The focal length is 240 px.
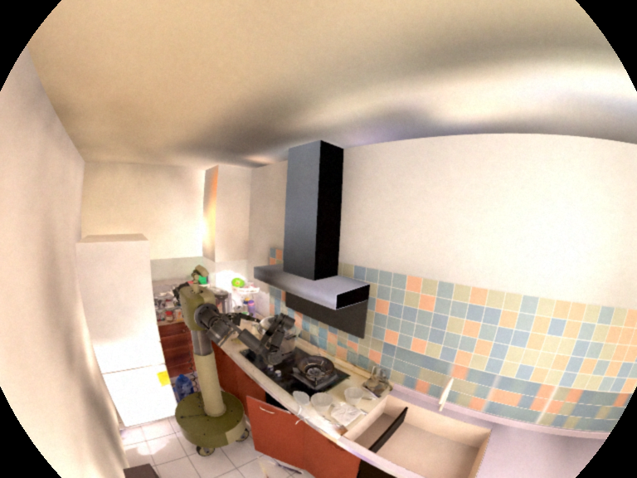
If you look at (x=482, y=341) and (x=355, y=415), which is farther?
(x=355, y=415)

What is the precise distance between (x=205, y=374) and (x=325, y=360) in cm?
87.9

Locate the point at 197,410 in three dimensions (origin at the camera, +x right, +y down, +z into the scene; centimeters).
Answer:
(-98.1, 139.2, 144.7)

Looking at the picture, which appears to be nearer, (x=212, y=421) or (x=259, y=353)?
(x=259, y=353)

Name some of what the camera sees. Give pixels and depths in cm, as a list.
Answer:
- black pot stand ring (300, 363): 153.6 cm
- open reddish-brown cabinet door (287, 438): 123.0 cm
- white plastic bag (339, 411): 113.3 cm

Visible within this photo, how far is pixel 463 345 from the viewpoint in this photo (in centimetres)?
107.8

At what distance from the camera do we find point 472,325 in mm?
1052

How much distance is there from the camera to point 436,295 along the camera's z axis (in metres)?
1.20

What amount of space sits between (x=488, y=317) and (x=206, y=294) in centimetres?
165.0

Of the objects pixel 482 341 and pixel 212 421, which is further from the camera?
pixel 212 421

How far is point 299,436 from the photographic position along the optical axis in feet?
3.91

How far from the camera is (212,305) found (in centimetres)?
132.3

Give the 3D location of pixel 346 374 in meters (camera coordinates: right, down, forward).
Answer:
(0.199, 0.974, 1.543)

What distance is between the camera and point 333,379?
1476 millimetres

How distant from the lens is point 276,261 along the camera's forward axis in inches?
86.35

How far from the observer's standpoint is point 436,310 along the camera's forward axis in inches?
47.30

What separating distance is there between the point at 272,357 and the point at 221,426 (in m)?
0.95

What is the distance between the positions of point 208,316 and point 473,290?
1.44m
